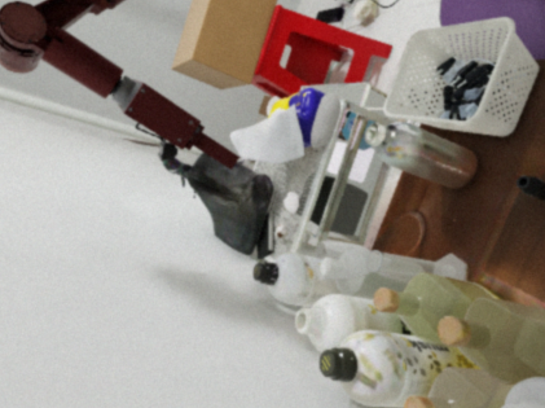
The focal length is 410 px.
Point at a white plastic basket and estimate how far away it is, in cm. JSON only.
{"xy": [425, 43], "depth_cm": 70.6}
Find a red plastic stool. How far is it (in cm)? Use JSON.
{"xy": [317, 42], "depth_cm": 179.6}
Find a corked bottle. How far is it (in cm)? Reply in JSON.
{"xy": [505, 336], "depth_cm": 41.7}
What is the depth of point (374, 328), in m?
0.553
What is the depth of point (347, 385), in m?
0.473
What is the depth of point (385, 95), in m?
0.795
